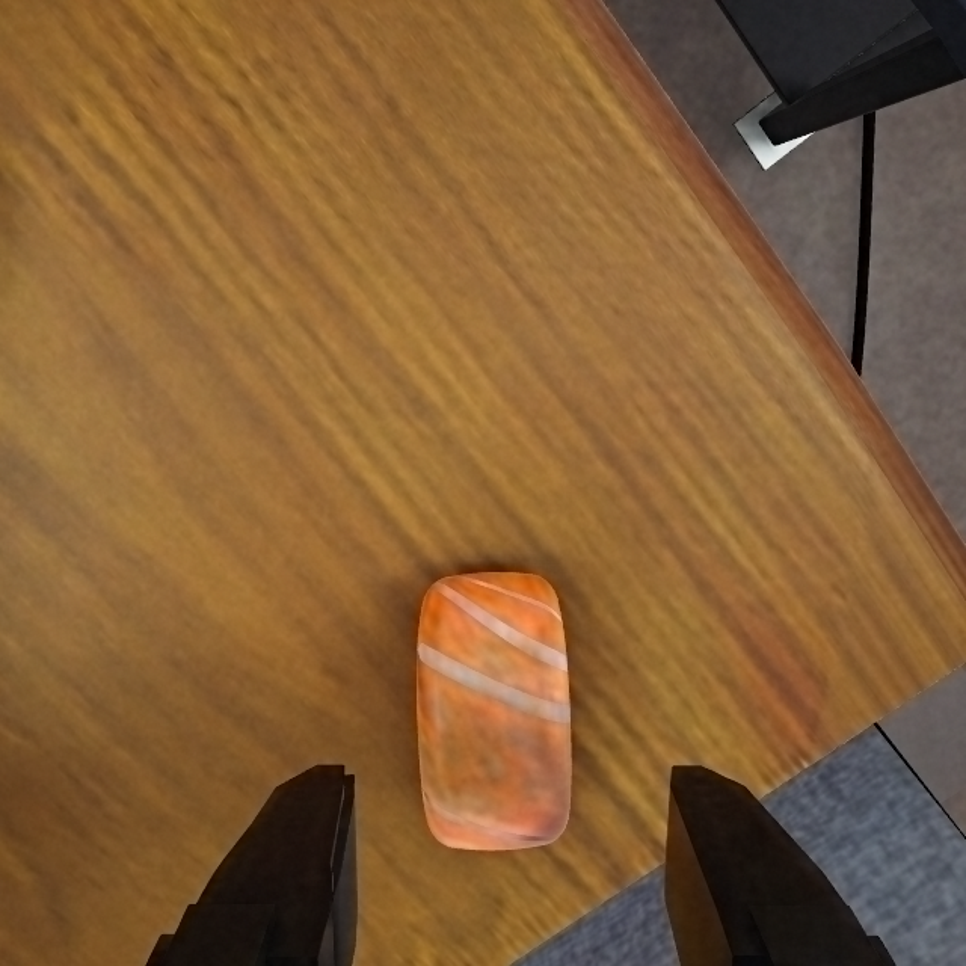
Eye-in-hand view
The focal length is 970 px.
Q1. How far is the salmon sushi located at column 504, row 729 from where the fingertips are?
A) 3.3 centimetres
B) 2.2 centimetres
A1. B

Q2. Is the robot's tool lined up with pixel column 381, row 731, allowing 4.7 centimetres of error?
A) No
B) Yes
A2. B

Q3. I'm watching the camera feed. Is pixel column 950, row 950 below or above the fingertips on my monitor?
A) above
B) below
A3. B

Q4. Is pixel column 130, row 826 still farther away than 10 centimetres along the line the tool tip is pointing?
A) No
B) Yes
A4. A

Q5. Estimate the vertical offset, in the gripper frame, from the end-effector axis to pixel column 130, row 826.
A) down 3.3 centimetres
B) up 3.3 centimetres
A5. A

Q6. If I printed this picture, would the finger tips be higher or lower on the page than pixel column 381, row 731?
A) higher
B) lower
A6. B

